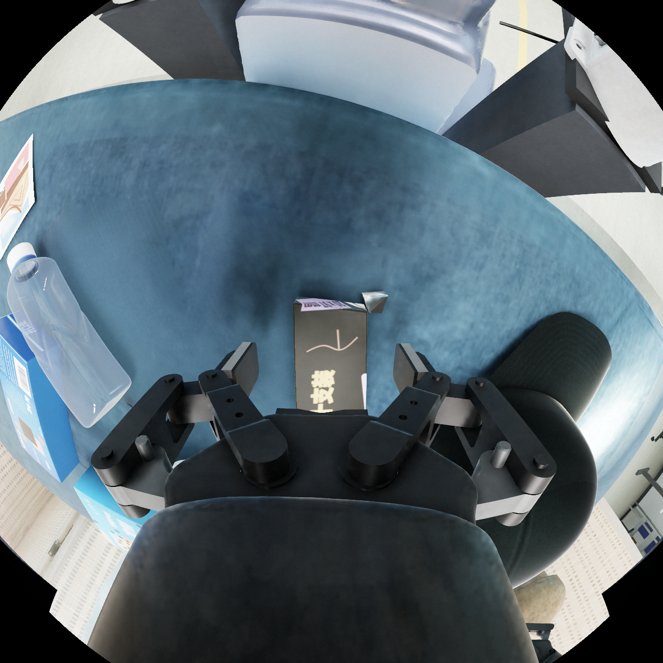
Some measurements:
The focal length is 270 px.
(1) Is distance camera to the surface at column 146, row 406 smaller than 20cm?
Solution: Yes
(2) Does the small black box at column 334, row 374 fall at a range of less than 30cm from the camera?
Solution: Yes
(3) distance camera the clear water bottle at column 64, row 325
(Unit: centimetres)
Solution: 14.1cm
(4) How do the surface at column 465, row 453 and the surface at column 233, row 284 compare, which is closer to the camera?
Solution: The surface at column 465, row 453
